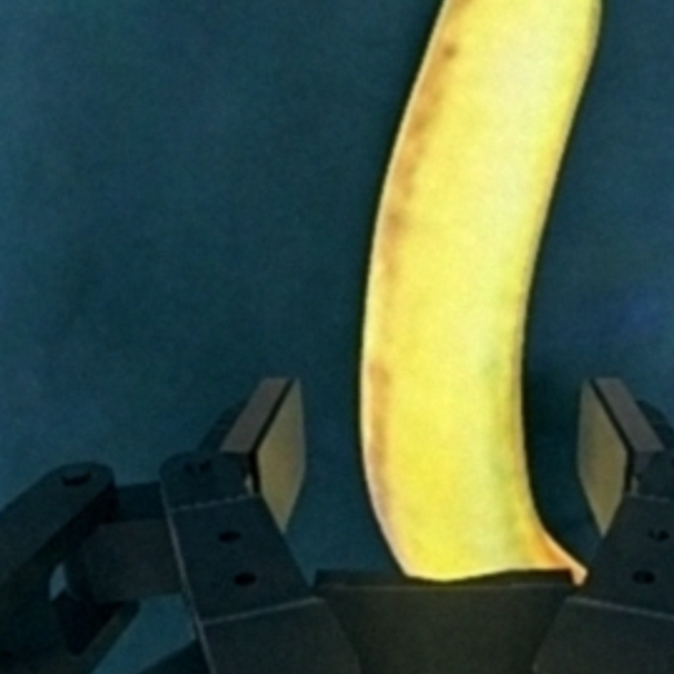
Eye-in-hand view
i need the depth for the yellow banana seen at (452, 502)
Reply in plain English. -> 0.148 meters from the camera.
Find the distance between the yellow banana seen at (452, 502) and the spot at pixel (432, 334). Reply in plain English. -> That's roughly 0.035 meters.
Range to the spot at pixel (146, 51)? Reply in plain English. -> It's about 0.163 meters away.
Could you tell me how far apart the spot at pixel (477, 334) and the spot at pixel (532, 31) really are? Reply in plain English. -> It comes to 0.056 meters.
